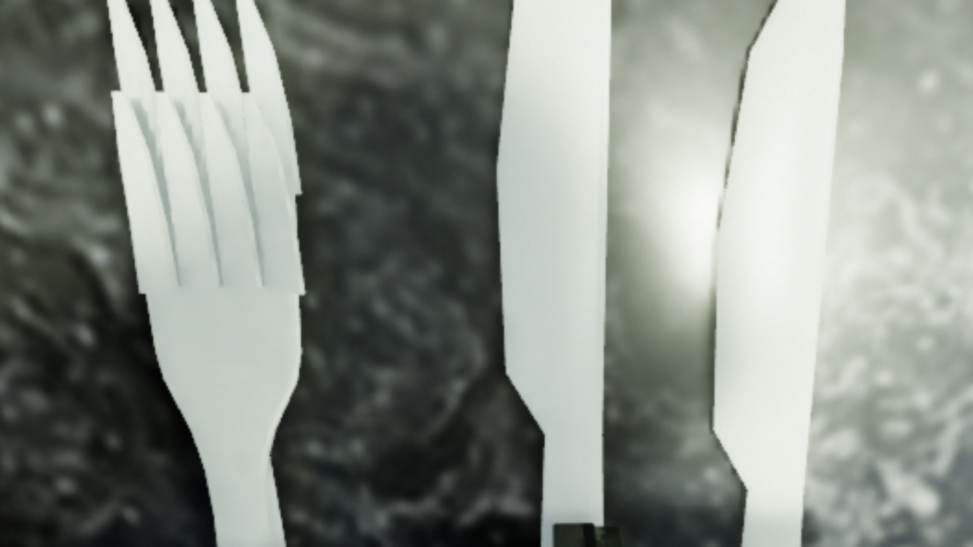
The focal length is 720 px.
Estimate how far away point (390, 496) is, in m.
0.12
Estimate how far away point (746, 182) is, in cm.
10.4
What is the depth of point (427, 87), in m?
0.10
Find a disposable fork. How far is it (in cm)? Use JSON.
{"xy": [228, 416], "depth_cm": 10.4}
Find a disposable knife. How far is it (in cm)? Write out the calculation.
Pixel: (558, 80)
Edges: (502, 285), (605, 286)
Apparent size = √((605 - 502)² + (286 - 285)²) = 103 px
Physical size ≈ 1.5 cm
Distance from the camera = focal length × physical size / apparent size = 720 × 1.5 / 103 = 10.5 cm
